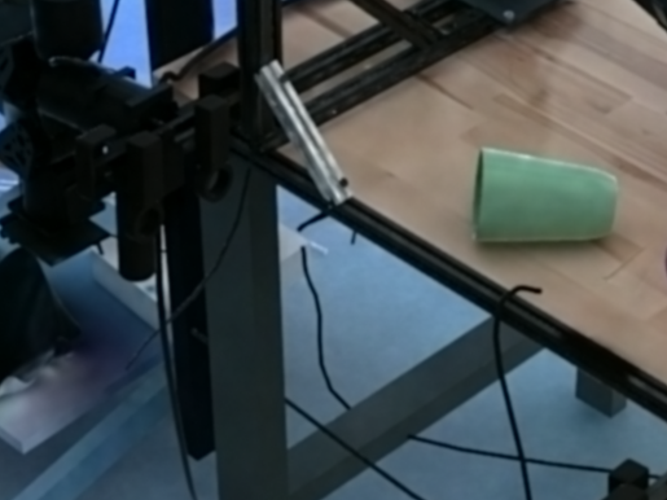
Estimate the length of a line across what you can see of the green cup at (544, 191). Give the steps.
Actual size ≈ 7.2 cm
Endpoints: (544, 159), (544, 239)
Size in the image = 239 − 159 = 80 px
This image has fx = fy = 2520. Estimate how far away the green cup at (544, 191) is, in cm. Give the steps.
Depth = focal length × actual size / size in the image = 2520 × 7.2 / 80 = 226.8 cm
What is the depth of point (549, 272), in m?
2.255
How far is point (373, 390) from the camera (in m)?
3.373
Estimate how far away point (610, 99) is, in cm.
247.8
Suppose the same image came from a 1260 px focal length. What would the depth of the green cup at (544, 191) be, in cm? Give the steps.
Depth = focal length × actual size / size in the image = 1260 × 7.2 / 80 = 113.4 cm
